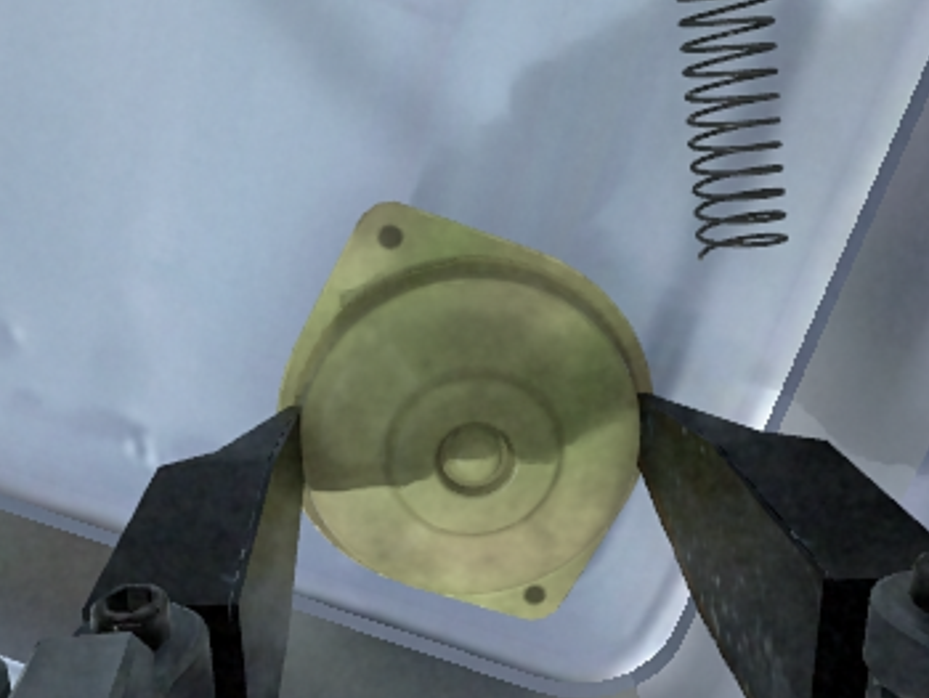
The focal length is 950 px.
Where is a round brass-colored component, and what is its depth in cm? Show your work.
Pixel: (526, 399)
Edge pixels: (300, 332), (628, 496)
Span in pixels = sqrt((628 - 300)**2 + (496 - 332)**2) = 367 px
Real span ~ 4.9 cm
Depth = focal length * real span / span in pixels = 950 * 4.9 / 367 = 12.7 cm
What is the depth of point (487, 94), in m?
0.135
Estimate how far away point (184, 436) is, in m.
0.158
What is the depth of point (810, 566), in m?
0.075
